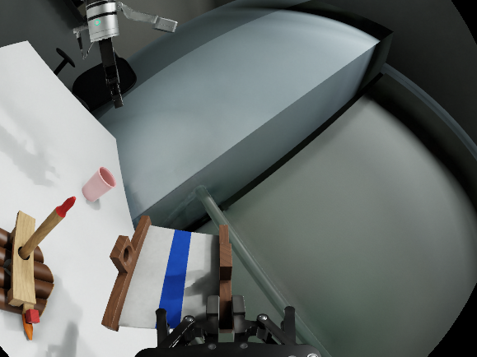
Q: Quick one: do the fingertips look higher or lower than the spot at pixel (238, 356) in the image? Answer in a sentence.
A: The fingertips are higher in the image.
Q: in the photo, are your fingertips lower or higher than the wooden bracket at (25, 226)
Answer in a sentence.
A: The fingertips are lower in the photo.
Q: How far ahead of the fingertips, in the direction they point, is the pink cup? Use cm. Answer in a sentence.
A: For the fingertips to be even with the pink cup, the arm must advance 31.0 centimetres.
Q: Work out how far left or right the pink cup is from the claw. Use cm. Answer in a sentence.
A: With respect to the gripper tips, the lateral displacement of the pink cup is 32.3 centimetres left.
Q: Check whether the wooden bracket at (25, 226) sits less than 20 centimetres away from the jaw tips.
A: no
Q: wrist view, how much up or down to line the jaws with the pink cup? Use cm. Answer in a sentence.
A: The up/down offset of the pink cup from the tool axis, in the gripper's frame, is 2.0 centimetres up.
